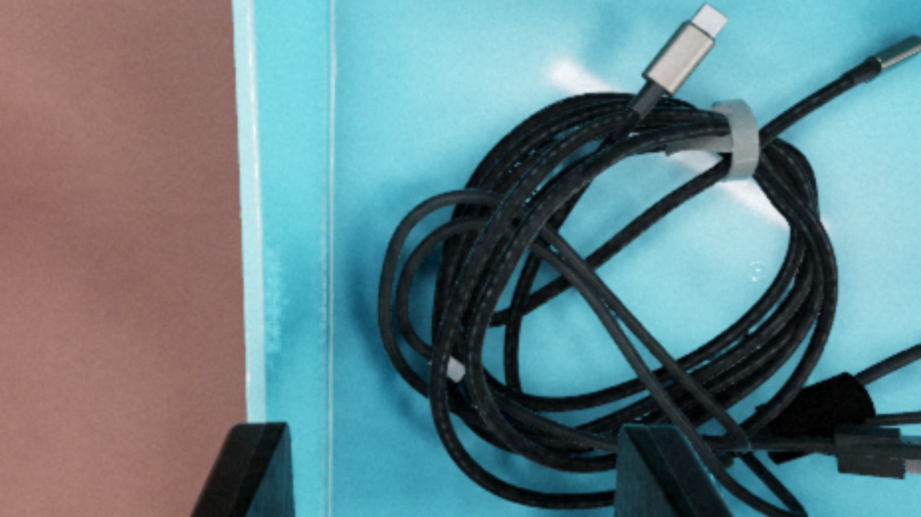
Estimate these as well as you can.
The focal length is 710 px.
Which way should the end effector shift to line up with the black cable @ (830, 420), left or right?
I'm going with right.
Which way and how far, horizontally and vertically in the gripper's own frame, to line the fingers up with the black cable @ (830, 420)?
Shift 13.6 centimeters to the right and 6.1 centimeters down.
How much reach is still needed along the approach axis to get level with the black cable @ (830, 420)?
That'd be 13.3 centimeters.
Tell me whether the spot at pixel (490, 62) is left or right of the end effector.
Easy: right.
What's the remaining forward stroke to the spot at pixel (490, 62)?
13.4 centimeters in the pointing direction.
